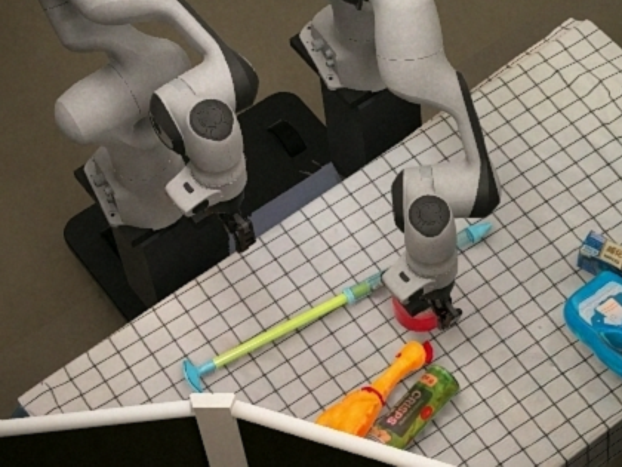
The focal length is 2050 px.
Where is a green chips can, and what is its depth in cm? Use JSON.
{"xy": [439, 384], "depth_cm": 351.1}
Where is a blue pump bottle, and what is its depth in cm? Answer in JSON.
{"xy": [609, 303], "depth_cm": 358.4}
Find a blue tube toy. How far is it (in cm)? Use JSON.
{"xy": [228, 356], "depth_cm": 361.5}
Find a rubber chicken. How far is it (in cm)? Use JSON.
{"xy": [366, 411], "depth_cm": 349.3}
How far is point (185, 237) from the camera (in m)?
3.85
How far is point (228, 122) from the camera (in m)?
3.15
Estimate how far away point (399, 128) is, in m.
4.07
